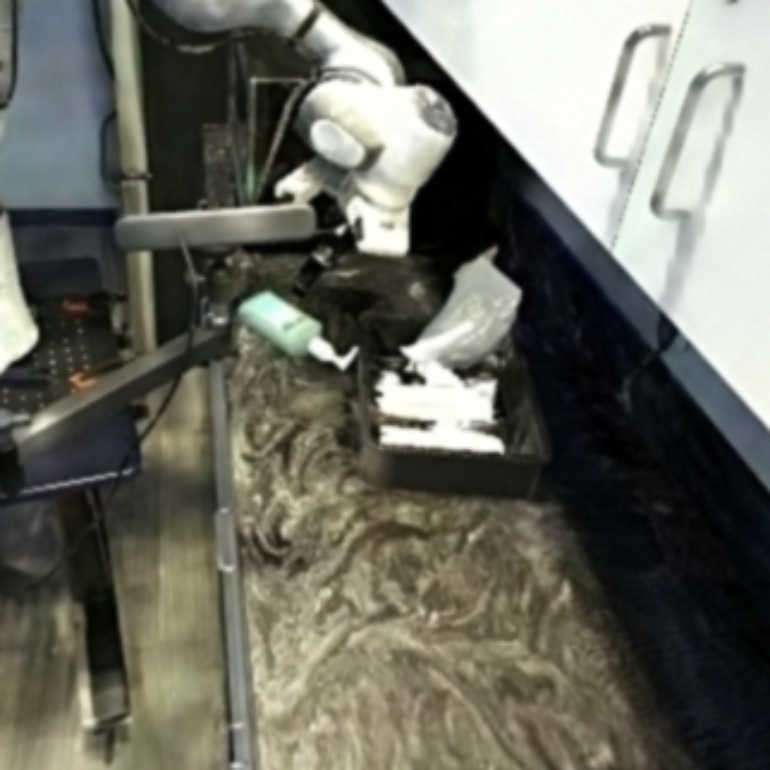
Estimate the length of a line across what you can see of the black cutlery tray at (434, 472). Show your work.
Physical size ≈ 24.4 cm
Edges: (361, 405), (540, 405)
Size in pixels = 540 - 361 = 179 px
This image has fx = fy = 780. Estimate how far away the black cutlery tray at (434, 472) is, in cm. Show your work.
Distance = focal length · physical size / size in pixels = 780 · 24.4 / 179 = 106.3 cm
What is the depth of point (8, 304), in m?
1.192
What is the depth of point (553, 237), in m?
1.390
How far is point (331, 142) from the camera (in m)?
0.928
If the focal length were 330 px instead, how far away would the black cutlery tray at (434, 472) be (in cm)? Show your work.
Distance = focal length · physical size / size in pixels = 330 · 24.4 / 179 = 45.0 cm
